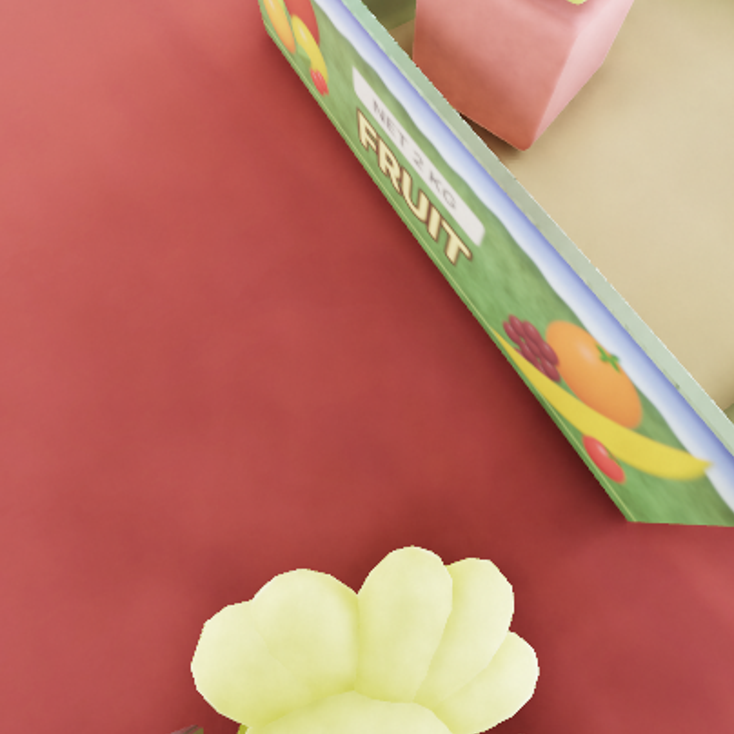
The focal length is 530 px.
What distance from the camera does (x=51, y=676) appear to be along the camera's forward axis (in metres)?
0.17

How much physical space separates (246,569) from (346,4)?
171 millimetres

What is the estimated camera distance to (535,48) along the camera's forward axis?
0.15 metres

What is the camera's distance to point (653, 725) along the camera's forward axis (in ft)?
0.55

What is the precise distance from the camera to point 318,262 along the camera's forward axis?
200 mm

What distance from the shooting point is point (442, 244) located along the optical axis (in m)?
0.18

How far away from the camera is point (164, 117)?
21.6cm

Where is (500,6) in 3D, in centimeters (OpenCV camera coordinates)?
(4.2, -11.6, 15.0)

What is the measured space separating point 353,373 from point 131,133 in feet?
0.46

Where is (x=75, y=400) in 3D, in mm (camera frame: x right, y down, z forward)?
(-100, 7, 191)

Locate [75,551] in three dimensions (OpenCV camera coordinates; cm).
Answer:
(-9.0, 5.3, 18.1)

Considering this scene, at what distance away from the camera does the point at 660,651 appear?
0.17m

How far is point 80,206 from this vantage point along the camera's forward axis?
208mm

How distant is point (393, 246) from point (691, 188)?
4.73 inches

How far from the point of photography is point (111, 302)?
198 mm
